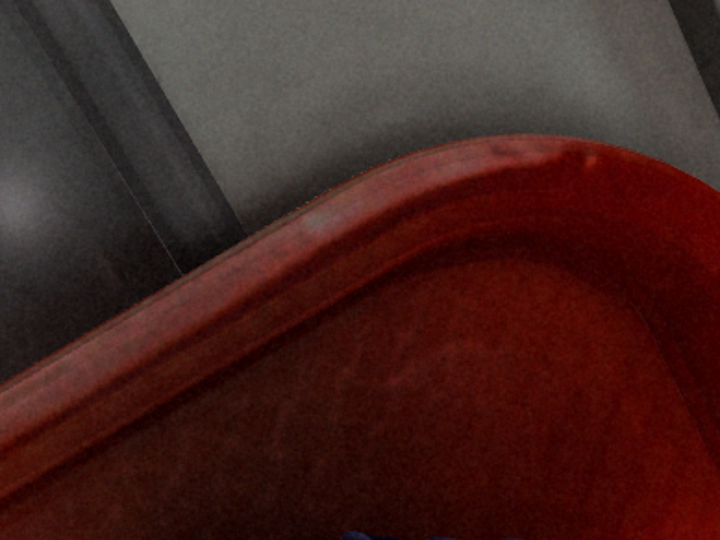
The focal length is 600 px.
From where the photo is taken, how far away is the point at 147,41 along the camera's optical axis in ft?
0.35

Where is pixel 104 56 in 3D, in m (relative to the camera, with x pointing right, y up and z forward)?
(-0.043, 0.035, 0.100)

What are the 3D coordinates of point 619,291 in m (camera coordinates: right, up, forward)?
(0.046, -0.004, 0.110)

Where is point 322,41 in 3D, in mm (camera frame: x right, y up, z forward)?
(-7, 40, 110)

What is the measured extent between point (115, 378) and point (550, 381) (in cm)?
7.5

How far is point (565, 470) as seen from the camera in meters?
0.11

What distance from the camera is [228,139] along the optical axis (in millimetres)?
109

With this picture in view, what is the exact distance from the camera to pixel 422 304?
0.346ft

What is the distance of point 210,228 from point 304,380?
0.103ft

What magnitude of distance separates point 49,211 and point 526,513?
143 millimetres

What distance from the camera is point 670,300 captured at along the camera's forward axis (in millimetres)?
105

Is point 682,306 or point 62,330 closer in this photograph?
point 682,306

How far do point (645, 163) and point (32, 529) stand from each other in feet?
0.38

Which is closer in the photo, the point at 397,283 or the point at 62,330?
the point at 397,283

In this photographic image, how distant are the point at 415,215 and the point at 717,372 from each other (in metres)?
0.06

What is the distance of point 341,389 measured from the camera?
0.10m

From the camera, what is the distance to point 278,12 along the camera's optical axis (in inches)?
4.28

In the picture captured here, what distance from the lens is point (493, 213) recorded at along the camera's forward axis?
0.09 metres

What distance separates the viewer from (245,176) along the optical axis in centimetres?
11.0
